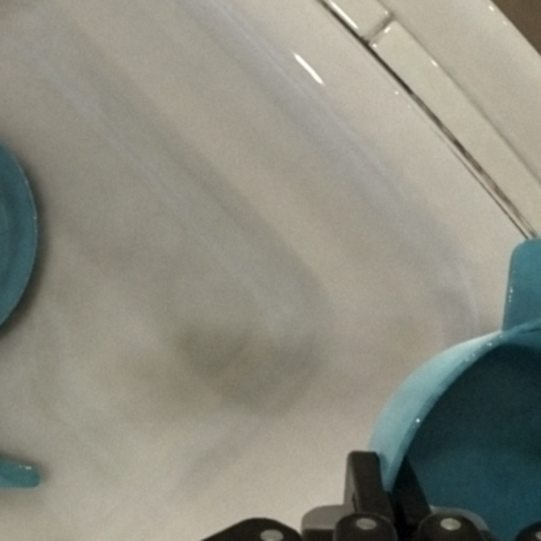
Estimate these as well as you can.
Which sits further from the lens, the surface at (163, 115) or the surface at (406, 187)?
Farther: the surface at (163, 115)
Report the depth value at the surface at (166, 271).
It's roughly 41 cm from the lens.
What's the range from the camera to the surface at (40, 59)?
Depth: 40 cm.
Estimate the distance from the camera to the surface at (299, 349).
I'd estimate 41 cm.
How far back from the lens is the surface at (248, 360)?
Close to 42 cm.
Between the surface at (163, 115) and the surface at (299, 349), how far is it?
It's about 17 cm.
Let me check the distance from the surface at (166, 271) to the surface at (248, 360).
roughly 8 cm
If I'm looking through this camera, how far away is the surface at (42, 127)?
40 cm, roughly.
